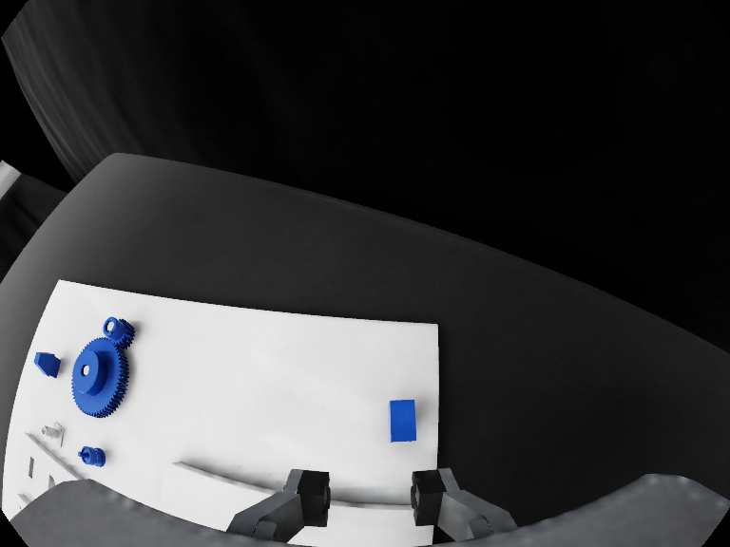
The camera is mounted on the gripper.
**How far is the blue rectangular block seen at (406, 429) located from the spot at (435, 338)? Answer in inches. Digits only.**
2.7

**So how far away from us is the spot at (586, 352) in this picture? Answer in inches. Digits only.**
6.9

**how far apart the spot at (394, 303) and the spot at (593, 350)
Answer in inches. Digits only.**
6.3

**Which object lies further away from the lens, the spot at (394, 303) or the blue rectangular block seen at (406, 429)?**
spot at (394, 303)

